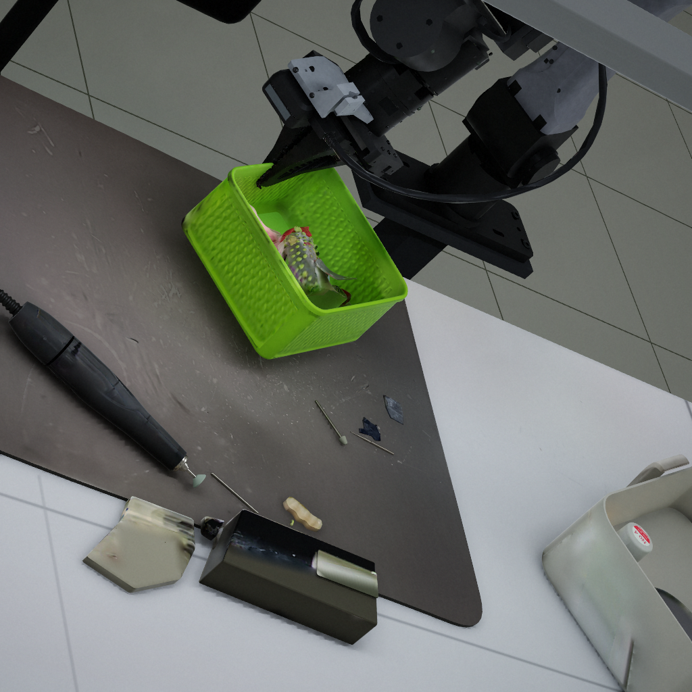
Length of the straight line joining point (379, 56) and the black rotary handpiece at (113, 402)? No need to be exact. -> 0.4 metres
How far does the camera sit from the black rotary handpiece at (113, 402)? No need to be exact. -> 1.8 metres
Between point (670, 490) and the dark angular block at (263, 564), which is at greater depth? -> point (670, 490)
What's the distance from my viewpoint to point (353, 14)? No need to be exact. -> 1.9 metres
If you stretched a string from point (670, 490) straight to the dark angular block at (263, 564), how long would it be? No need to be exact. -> 0.6 metres
